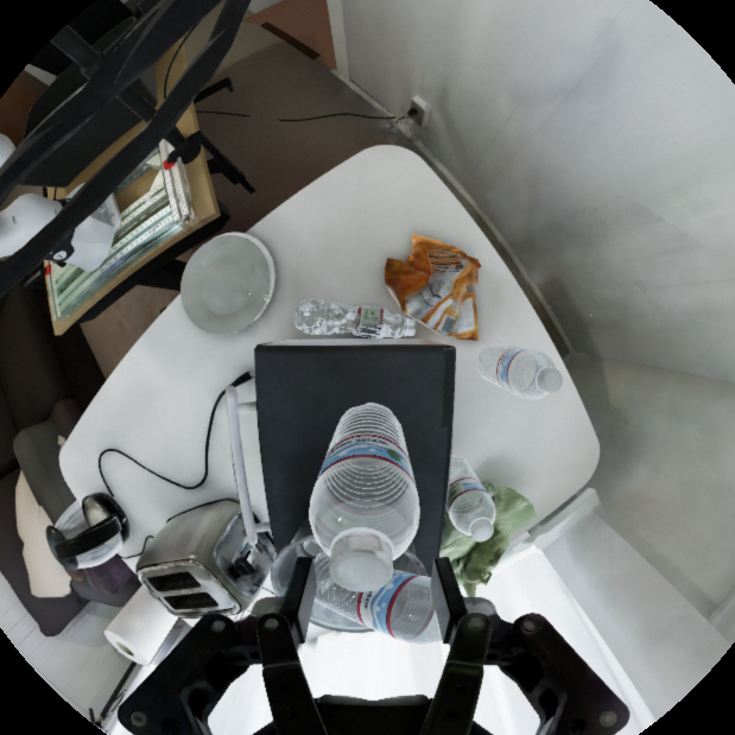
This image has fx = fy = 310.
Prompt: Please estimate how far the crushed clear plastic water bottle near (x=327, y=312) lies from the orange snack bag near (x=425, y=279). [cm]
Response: 14.8 cm.

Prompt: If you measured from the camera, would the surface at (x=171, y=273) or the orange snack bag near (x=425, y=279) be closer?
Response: The orange snack bag near (x=425, y=279).

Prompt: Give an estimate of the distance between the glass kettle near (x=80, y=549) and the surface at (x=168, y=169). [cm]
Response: 79.9 cm.

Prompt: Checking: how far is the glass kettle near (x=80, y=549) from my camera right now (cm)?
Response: 36.8 cm.

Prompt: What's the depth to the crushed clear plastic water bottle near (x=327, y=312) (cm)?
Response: 44.6 cm.

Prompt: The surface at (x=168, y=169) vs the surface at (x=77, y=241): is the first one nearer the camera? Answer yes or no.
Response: No.

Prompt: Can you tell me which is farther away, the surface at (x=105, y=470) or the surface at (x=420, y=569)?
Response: The surface at (x=105, y=470).

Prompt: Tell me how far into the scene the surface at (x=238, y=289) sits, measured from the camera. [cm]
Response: 48.7 cm.

